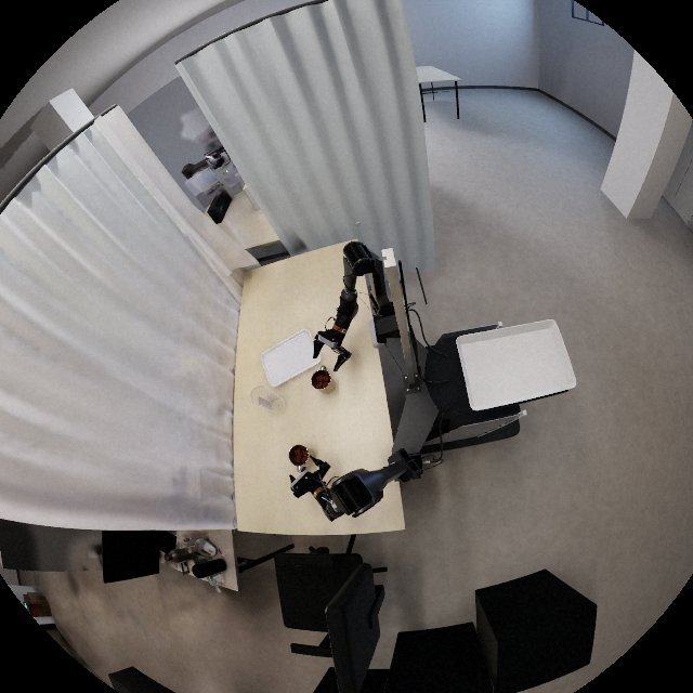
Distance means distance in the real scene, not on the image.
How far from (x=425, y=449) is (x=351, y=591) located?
0.972 m

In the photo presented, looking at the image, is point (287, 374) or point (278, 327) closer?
point (287, 374)

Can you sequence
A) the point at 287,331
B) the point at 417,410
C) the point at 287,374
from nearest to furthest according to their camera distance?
the point at 417,410
the point at 287,374
the point at 287,331

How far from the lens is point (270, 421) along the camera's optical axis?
1169 millimetres

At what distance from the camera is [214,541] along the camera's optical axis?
3.210 ft

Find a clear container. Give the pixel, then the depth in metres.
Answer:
(272, 401), 1.069 metres

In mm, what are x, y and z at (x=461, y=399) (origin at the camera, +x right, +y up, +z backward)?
(431, -196, -997)

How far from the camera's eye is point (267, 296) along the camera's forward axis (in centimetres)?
147.9

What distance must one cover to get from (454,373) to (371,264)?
532 mm

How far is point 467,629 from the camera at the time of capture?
97.7 cm

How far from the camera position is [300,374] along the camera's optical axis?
1229 mm

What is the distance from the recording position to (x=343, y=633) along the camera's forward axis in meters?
0.524

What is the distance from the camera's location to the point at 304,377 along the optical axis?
3.993 ft

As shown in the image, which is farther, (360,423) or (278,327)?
(278,327)

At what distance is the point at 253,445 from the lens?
1.139 m

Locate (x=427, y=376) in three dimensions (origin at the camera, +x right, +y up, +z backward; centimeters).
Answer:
(31.1, -11.5, -106.6)

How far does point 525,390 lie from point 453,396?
0.294 meters

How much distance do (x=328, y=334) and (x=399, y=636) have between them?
185.8 centimetres

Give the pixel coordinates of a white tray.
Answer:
(299, 351)
